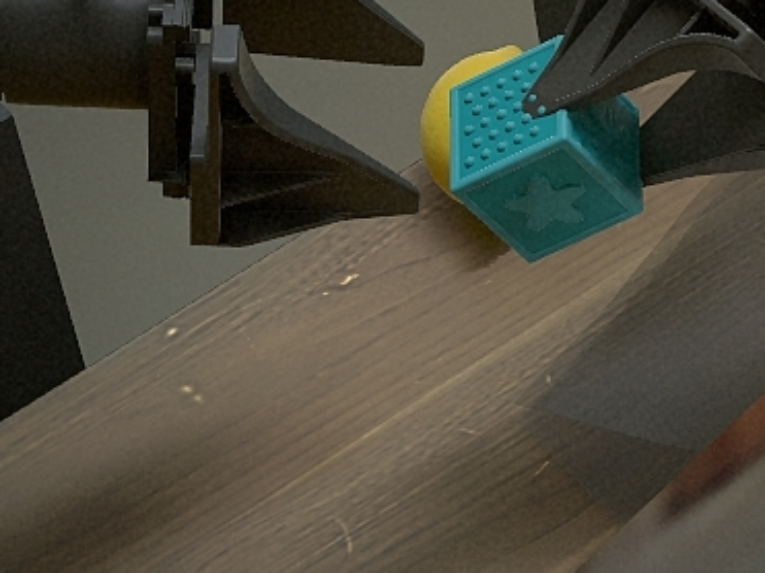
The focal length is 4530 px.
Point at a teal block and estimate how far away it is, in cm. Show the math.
Position in the image: (563, 163)
Opposite edges: (503, 62), (586, 238)
Apparent size = √((586 - 503)² + (238 - 62)²) = 195 px
Real size ≈ 7.5 cm
Depth = focal length · real size / apparent size = 4530 · 7.5 / 195 = 174.2 cm
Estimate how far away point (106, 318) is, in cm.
307.7
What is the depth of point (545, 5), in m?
2.418
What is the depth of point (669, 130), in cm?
175.3
